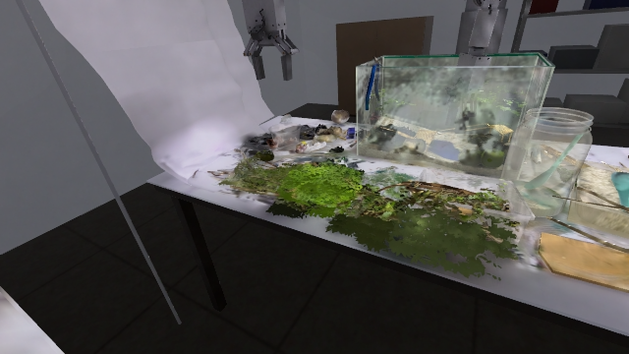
closer one (the leaves @ column 468, row 245, the point at column 360, row 225): the leaves @ column 468, row 245
nearest to cam (the point at column 215, row 302|the point at column 371, row 200): the point at column 371, row 200
the point at column 446, row 266 distance from viewpoint: 445 millimeters
depth of the point at column 623, row 289: 404 millimeters
camera-to-point at column 504, row 303 distance: 437 millimeters
